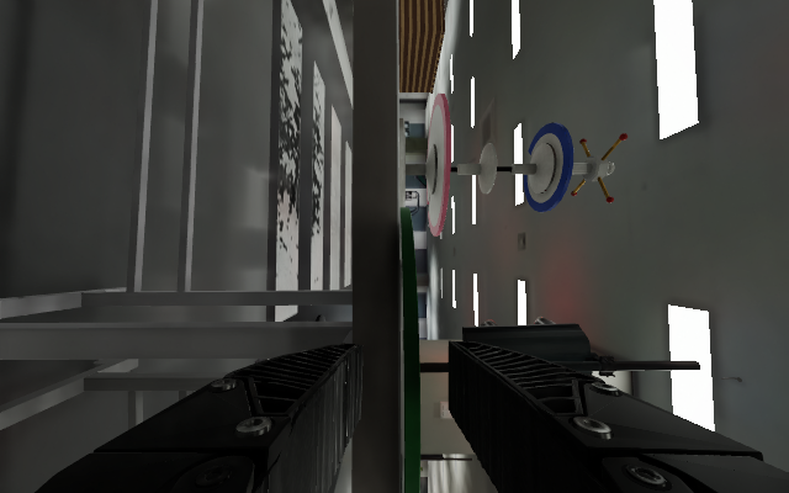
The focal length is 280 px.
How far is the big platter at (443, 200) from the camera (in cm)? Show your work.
True size ≈ 20.3 cm
Edge pixels: (437, 236), (441, 93)
Apparent size = sqrt((441 - 437)^2 + (236 - 93)^2) = 143 px
Depth = focal length * true size / apparent size = 280 * 20.3 / 143 = 39.7 cm
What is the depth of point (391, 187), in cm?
14.7
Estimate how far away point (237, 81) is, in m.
1.329
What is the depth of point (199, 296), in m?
0.595
